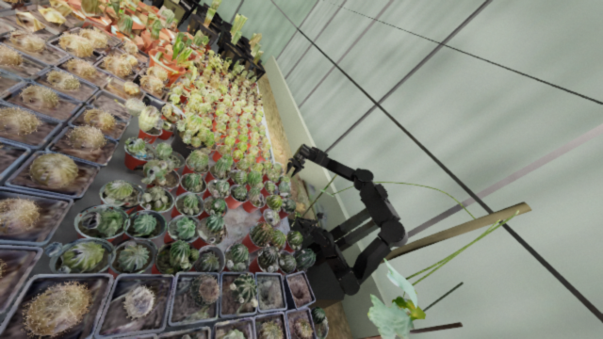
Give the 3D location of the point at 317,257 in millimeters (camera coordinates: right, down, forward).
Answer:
(124, 662, 1478)

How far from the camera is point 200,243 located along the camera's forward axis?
2.563ft

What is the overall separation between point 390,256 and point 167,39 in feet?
8.086

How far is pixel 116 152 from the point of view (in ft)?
2.759

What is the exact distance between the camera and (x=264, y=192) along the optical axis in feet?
4.090

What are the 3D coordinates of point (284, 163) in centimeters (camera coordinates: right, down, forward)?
(-24.8, -8.7, 279.9)

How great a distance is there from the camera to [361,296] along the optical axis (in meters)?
1.713

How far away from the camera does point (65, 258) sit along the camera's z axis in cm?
48.0

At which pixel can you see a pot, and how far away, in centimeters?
[176,230], 71.3 centimeters

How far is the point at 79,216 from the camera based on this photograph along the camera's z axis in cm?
56.3

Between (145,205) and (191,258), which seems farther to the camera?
(145,205)

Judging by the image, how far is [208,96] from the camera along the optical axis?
1.437 metres

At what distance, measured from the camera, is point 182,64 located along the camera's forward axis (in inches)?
51.20

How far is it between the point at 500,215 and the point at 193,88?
2.135 m

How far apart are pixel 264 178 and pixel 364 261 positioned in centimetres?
79.1

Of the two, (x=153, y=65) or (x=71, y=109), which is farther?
(x=153, y=65)

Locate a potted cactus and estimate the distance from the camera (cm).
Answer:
(302, 317), 82.3 cm

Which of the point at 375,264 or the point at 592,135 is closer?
the point at 375,264

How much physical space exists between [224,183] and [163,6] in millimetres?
1931
